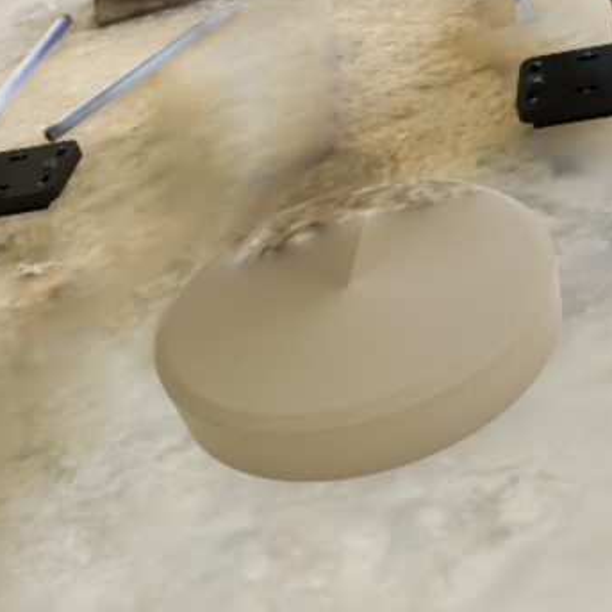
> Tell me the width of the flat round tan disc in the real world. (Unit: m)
0.204 metres
